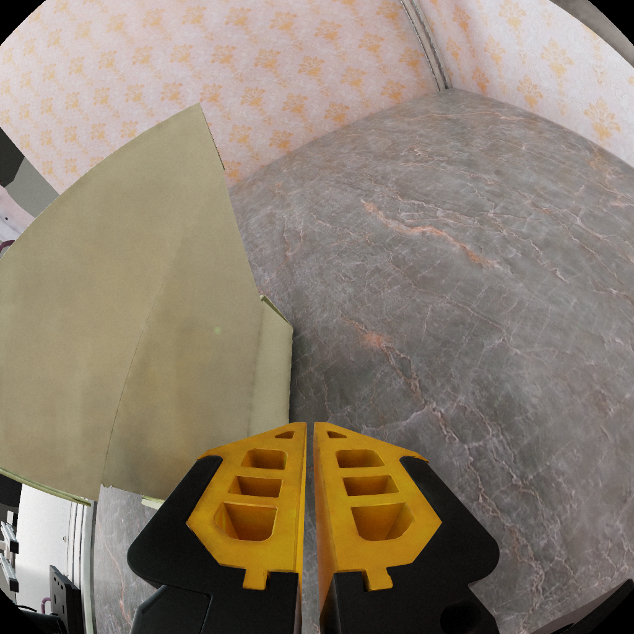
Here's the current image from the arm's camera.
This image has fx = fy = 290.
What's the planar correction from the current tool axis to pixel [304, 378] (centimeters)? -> Left 0.5 centimeters; down 4.7 centimeters
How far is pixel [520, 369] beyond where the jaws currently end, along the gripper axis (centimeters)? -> 3.8 centimeters
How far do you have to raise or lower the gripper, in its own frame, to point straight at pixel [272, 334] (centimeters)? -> Down 1.8 centimeters
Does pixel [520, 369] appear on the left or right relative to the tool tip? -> Right
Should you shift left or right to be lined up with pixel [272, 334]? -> Left
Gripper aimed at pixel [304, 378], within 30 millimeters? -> No
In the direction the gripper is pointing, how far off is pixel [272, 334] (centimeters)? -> 11.5 centimeters
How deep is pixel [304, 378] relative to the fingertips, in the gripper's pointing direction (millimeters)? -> 100 millimeters
